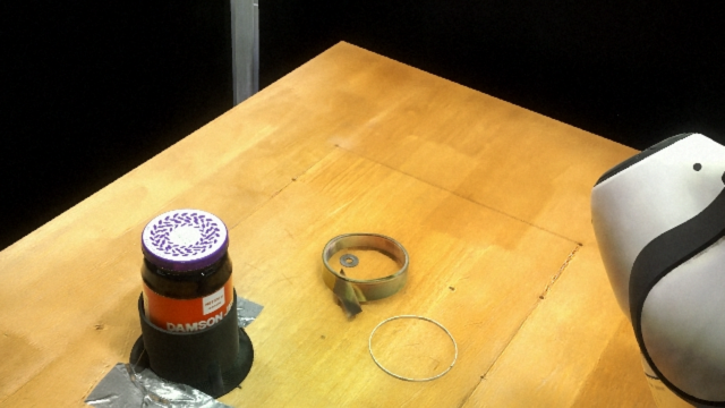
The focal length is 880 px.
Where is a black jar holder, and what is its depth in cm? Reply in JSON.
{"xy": [220, 350], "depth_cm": 72.0}
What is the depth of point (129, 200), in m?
0.930
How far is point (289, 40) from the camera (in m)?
1.314
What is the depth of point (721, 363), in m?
0.386
